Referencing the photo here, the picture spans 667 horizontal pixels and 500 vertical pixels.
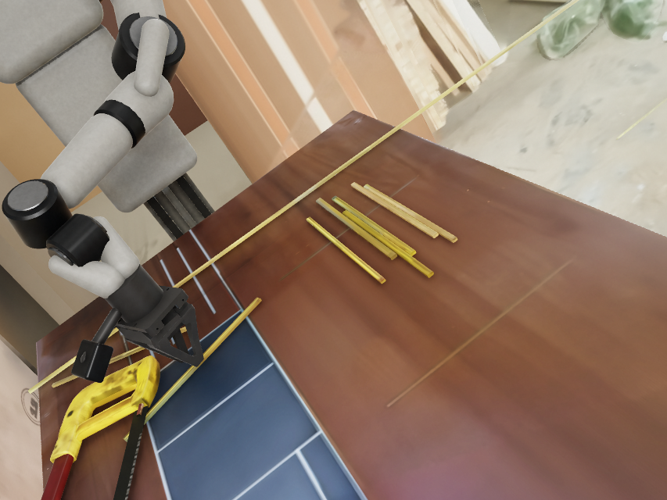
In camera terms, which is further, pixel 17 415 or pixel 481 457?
pixel 17 415

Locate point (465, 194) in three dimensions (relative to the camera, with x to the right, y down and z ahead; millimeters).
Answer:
(164, -68, 905)

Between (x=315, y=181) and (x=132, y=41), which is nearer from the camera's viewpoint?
(x=132, y=41)

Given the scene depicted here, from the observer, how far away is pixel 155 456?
2.676 ft

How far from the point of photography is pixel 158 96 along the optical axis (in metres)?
0.92

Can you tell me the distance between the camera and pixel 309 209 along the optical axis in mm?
1089

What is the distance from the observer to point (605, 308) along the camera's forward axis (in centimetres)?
65.1

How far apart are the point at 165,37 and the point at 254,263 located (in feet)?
1.09

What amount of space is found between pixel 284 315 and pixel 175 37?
0.40 metres

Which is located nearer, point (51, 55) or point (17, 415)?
point (51, 55)

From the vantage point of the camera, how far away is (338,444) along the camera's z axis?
2.255 feet

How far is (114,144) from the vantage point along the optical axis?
0.88 metres

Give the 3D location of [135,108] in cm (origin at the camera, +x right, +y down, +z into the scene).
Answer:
(-24.7, -17.7, 90.2)

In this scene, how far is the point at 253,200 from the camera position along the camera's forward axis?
1.22m

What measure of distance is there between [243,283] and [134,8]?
0.40m

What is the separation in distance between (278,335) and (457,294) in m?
0.23

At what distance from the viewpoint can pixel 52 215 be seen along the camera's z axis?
0.81 metres
